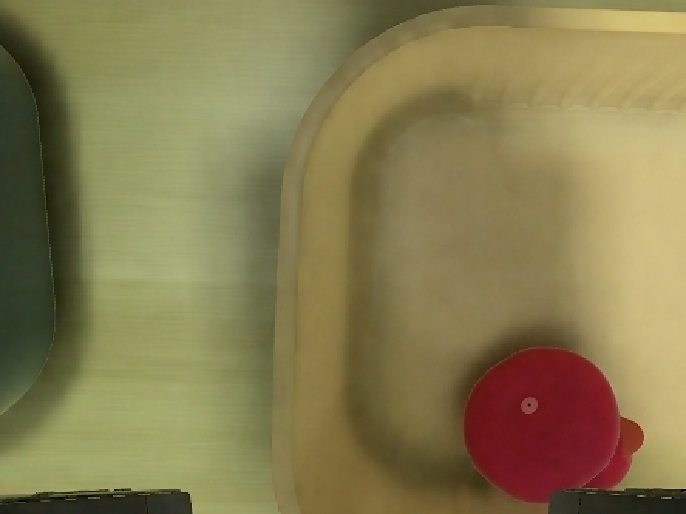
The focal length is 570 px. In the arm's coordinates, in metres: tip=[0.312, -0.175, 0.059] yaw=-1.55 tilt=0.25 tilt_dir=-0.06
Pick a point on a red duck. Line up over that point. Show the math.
Red duck: at (515, 409)
Going straight down, the gripper lands at: (382, 330)
Gap right in the picture ≈ 0.041 m
Gap up in the picture ≈ -0.018 m
Picture right, in the arm's axes = (cos(yaw), sin(yaw)) = (cos(-1.55), sin(-1.55)) = (0.021, -1.000)
Picture up, in the arm's axes = (-sin(yaw), cos(yaw)) = (1.000, 0.021)
Move = gap right × picture right + gap up × picture up = 0.041 × (0.021, -1.000) + (-0.018) × (1.000, 0.021) = (-0.017, -0.041) m
Goal = tip + move = (0.312, -0.175) + (-0.017, -0.041) = (0.295, -0.216) m
Distance to move = √((-0.017)² + (-0.041)²) = 0.044 m
Lined up already (within 0.02 m)? 0.044 ≥ 0.02, so no
